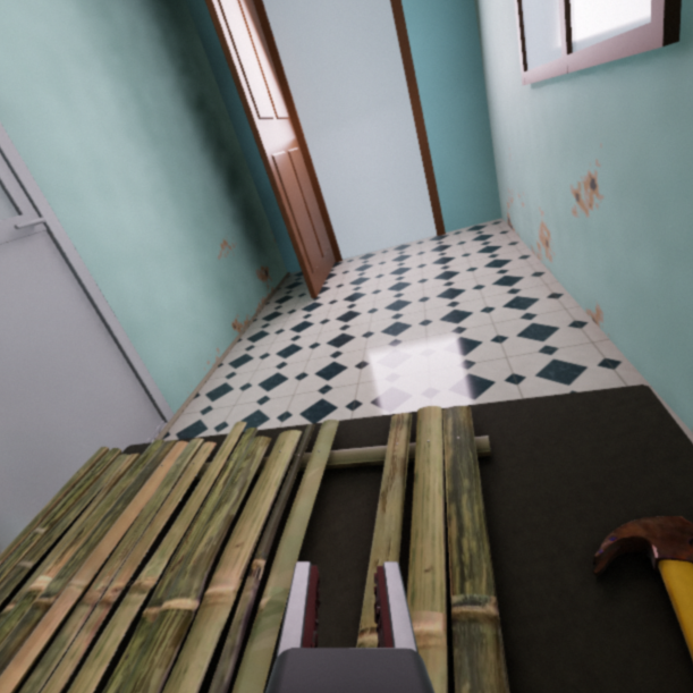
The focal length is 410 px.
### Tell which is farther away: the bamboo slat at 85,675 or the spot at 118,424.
the spot at 118,424

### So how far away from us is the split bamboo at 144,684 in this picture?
0.37m

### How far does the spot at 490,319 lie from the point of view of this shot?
1.89m

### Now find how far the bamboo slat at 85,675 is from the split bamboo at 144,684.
0.08m

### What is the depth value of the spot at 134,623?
0.47m

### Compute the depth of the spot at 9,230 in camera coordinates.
1.38m

